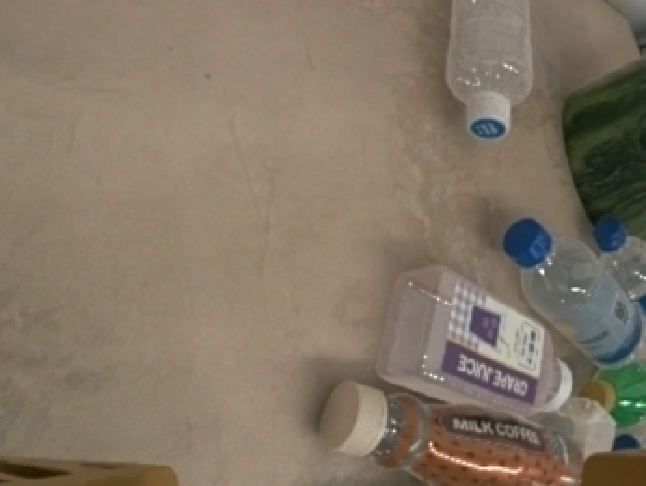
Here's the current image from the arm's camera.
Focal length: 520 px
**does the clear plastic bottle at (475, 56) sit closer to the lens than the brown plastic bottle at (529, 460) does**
no

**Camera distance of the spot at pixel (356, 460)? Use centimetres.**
roughly 26.7 cm

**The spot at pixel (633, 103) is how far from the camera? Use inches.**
roughly 15.6 in

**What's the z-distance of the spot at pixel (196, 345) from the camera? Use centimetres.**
roughly 23.2 cm

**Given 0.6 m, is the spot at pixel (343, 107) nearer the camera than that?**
yes

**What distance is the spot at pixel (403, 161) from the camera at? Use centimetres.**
roughly 33.0 cm

